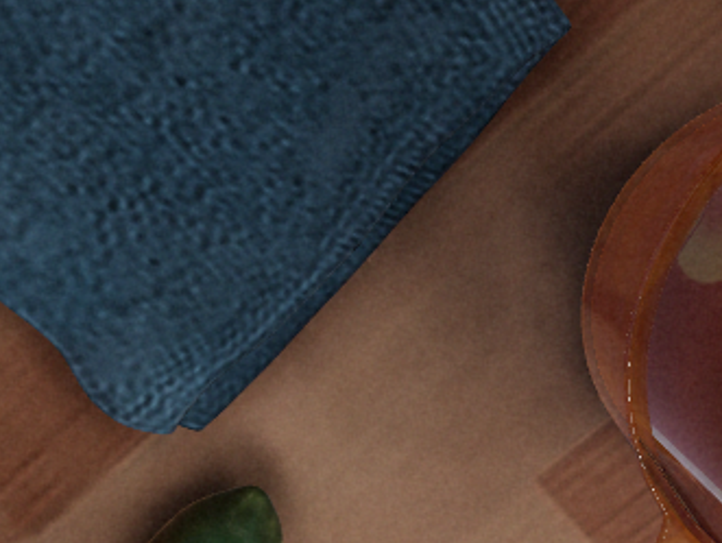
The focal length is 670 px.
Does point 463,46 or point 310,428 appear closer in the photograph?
point 463,46

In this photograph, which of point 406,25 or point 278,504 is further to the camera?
point 278,504

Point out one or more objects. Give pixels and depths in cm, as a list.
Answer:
- blue folded cloth (33,14): 11.4 cm

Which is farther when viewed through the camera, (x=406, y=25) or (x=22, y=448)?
(x=22, y=448)

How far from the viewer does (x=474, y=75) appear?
0.112m

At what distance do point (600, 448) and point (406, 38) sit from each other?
8.8 cm

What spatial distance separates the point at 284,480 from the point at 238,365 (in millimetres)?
28

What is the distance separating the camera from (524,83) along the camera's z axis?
0.123 m

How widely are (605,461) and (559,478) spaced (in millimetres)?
10

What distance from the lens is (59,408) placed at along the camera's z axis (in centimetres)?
13.3

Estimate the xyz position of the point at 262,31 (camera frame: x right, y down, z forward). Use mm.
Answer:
(-16, -38, 113)

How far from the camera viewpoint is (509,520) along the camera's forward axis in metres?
0.137

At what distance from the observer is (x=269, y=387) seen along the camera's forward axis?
0.132m

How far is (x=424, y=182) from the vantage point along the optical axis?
0.398 feet

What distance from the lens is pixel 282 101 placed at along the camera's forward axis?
114mm

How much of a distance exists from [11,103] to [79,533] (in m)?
0.085

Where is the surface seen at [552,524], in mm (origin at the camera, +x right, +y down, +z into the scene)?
(41, 54, 137)

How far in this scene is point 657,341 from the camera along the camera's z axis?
9.9 centimetres
